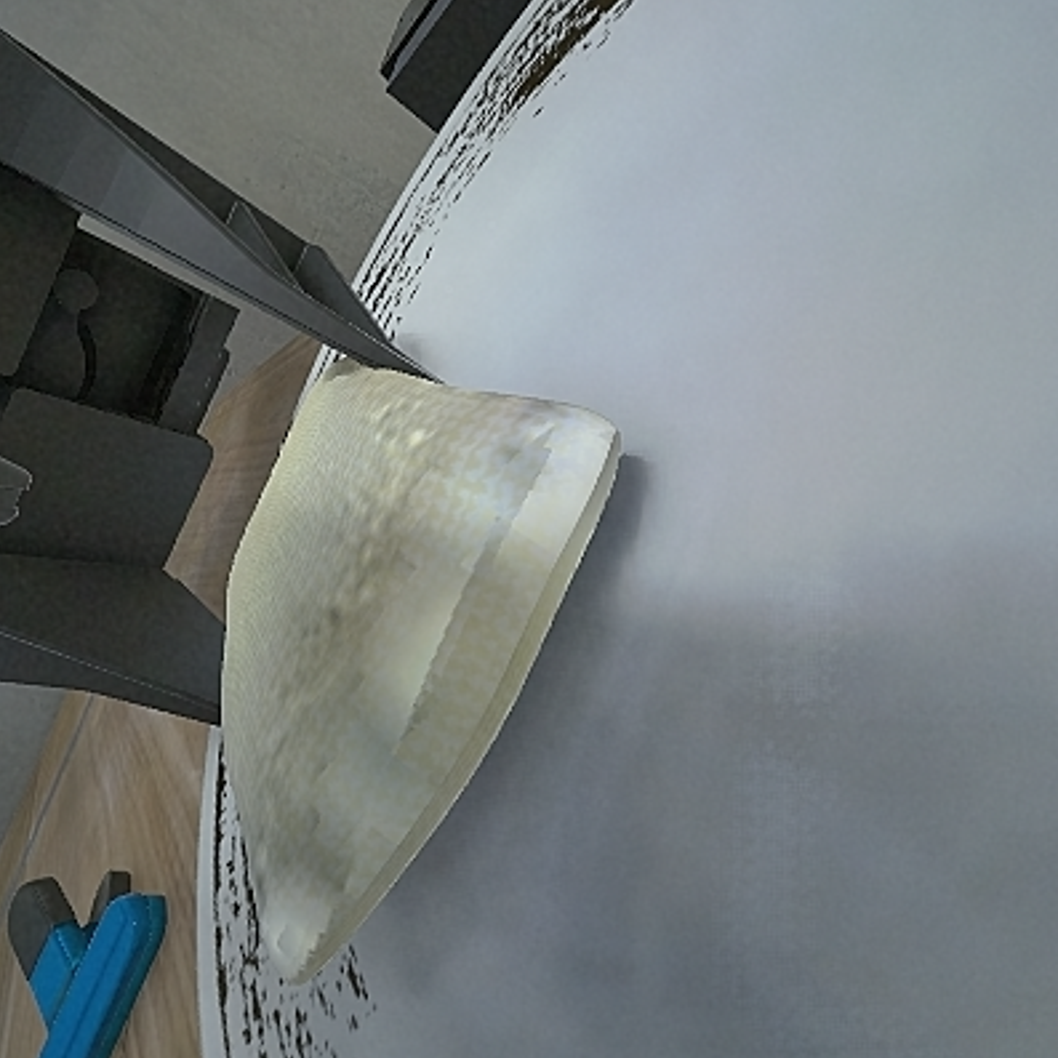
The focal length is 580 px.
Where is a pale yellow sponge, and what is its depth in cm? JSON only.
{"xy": [433, 497], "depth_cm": 8.1}
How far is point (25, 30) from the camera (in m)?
0.669
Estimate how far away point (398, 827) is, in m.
0.072
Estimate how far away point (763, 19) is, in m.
0.104
